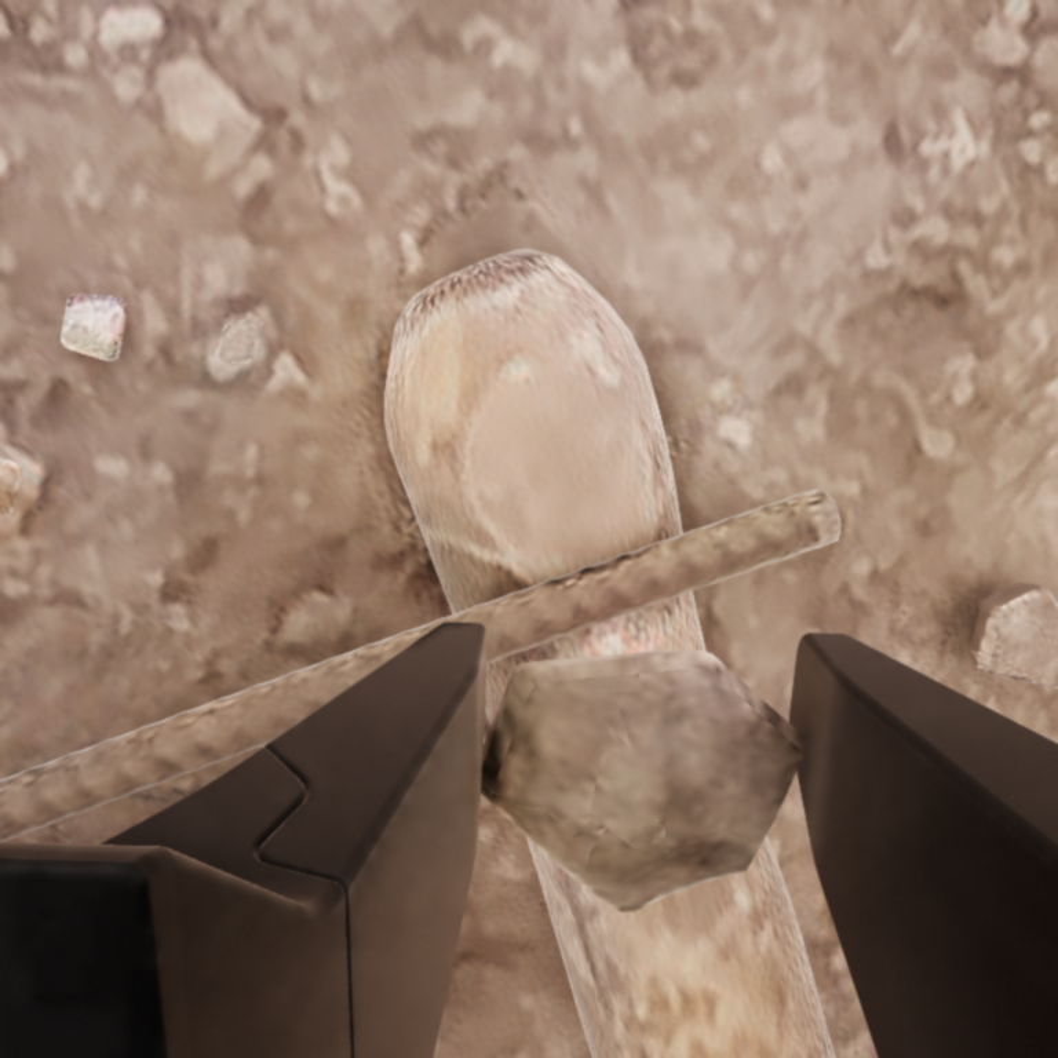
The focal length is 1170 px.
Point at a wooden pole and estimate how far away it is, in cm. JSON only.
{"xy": [561, 407], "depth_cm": 20.6}
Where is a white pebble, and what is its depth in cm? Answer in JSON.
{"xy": [104, 321], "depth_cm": 23.4}
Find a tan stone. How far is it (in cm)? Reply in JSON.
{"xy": [575, 756], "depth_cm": 10.2}
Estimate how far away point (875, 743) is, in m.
0.087
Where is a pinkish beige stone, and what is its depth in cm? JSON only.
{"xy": [1007, 627], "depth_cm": 25.2}
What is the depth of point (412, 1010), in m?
0.078
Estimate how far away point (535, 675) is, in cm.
10.1
